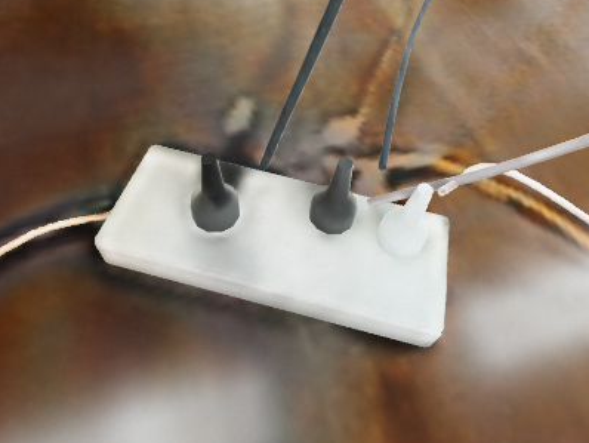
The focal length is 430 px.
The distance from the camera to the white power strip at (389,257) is 31.1 cm.
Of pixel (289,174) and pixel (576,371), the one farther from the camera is pixel (289,174).
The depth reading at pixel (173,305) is 31.6 cm.
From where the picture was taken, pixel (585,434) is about 29.0 cm away.
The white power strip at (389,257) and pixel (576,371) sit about 15.8 cm from each other.
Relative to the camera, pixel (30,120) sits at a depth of 39.8 cm.
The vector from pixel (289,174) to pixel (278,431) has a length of 20.6 cm.
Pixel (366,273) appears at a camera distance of 30.3 cm.
